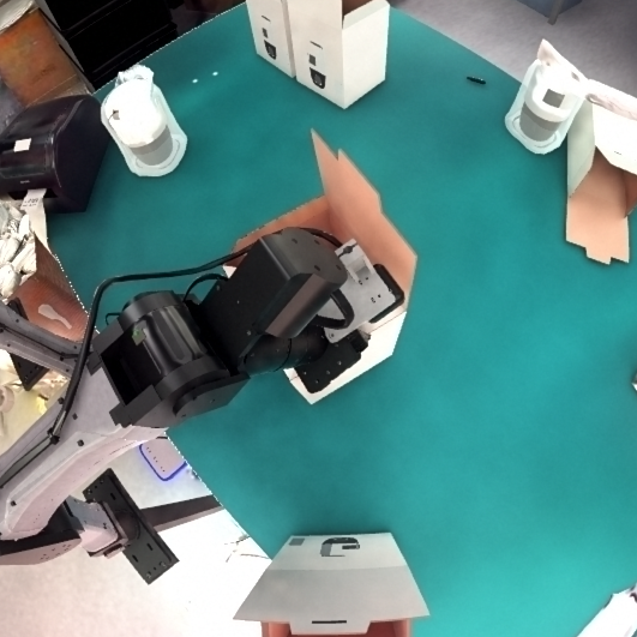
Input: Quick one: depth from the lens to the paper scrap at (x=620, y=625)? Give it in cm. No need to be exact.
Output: 53cm
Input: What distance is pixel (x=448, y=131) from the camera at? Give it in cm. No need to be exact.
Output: 89cm
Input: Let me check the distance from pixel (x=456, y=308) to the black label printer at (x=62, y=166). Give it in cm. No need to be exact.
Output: 85cm
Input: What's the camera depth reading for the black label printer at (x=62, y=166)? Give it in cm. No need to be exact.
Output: 77cm
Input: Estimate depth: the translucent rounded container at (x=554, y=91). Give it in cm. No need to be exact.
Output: 70cm
